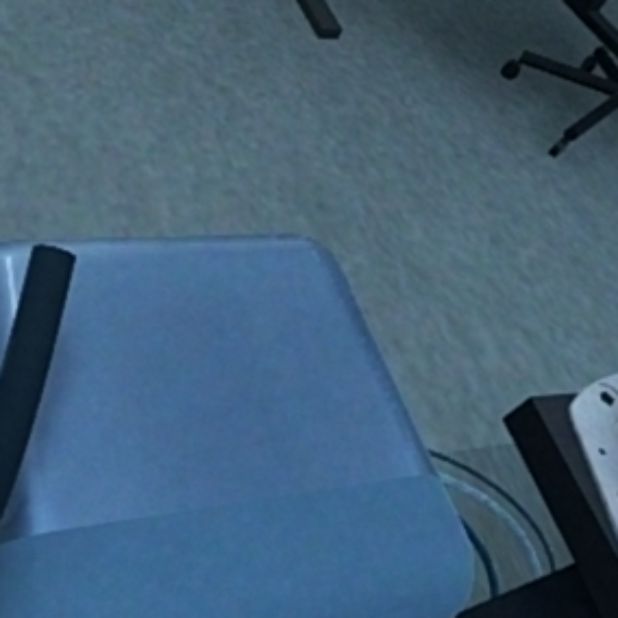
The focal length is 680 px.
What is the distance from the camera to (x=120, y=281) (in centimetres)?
30.0

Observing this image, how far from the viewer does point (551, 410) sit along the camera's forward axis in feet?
1.202

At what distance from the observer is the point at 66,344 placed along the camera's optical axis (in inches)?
10.58

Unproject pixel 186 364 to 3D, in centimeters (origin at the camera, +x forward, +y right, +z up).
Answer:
(28.7, -5.5, -2.5)

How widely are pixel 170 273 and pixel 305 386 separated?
0.082m

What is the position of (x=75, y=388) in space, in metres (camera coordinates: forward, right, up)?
(0.258, -0.096, -0.033)

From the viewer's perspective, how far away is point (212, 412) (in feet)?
0.911

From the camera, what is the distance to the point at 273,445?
11.03 inches

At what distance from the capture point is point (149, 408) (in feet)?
0.876

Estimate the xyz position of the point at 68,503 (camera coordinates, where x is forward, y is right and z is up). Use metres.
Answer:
(0.230, -0.088, -0.071)

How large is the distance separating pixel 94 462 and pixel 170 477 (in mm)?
30

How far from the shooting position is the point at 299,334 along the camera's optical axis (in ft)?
1.057

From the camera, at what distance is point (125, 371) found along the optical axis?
27.3 centimetres

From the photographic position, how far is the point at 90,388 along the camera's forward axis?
0.857ft
